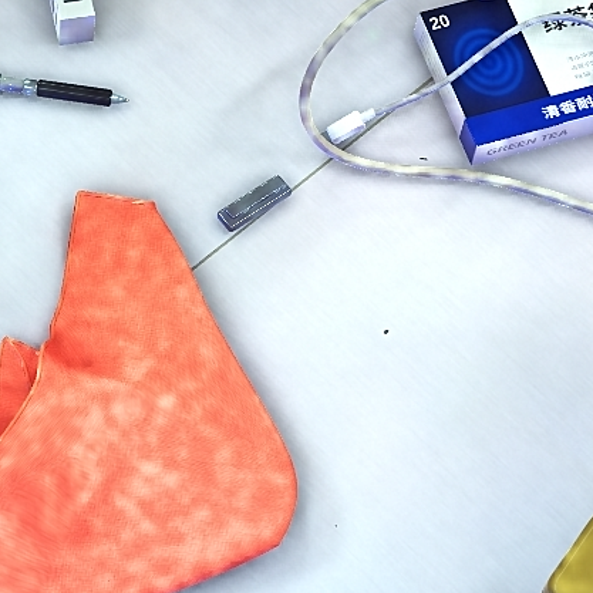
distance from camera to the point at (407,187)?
Its depth is about 1.65 m.
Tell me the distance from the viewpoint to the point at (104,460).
1.51 m from the camera.
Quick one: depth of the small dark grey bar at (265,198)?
The depth is 1.63 m.
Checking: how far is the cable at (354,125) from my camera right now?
1.65 m, roughly.
